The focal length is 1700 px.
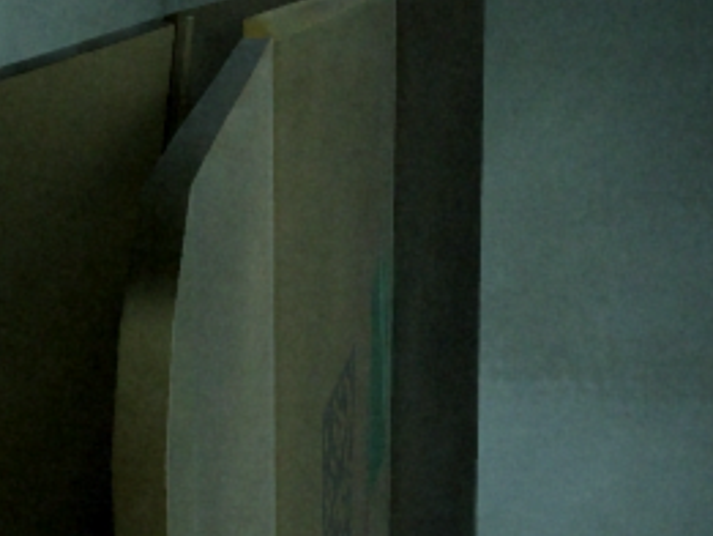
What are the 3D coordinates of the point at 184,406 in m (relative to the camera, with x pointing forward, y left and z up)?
(0.102, 0.010, -0.008)

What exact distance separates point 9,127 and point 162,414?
66 mm

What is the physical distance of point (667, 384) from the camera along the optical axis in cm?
67.7

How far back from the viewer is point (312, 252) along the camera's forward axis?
0.711 ft

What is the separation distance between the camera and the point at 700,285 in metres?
0.660

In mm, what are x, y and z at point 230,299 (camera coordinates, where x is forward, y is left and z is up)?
(133, 10, -2)

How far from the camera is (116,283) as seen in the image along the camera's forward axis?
0.177m

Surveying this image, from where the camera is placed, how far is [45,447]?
6.66 inches

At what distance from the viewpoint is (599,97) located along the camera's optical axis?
63.2cm

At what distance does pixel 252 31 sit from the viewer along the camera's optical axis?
0.178 m

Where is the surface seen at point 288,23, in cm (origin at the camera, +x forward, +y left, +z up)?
(19.4, 0.8, 2.7)

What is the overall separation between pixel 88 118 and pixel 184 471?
0.232 feet

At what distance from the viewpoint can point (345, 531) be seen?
0.266 metres

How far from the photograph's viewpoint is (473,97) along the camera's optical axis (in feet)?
1.307
